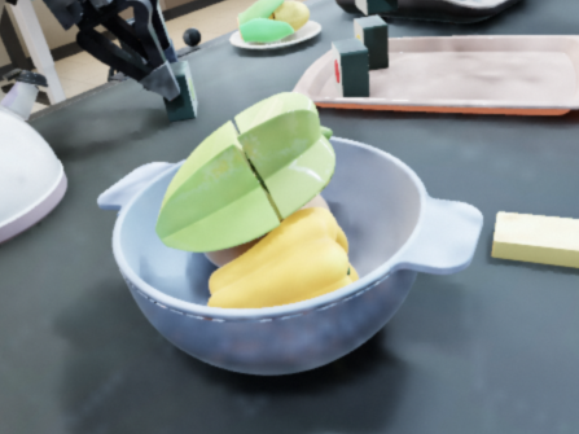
How much more depth does the pink rectangular slab at (x=504, y=65) have than the green toy vegetable at (x=250, y=165)?
Answer: 9.6 in
How much more depth does the green sushi slice at (x=365, y=0) have than the point at (x=99, y=323)?
Answer: 4.8 in
How much more depth does the point at (x=126, y=391) have than the point at (x=312, y=319)?
Answer: 1.8 in
How much more depth does the point at (x=434, y=166) have than the point at (x=189, y=192)?
Answer: 5.1 in
How much more depth does the point at (x=337, y=201) have than the point at (x=371, y=356)?
Answer: 2.0 in
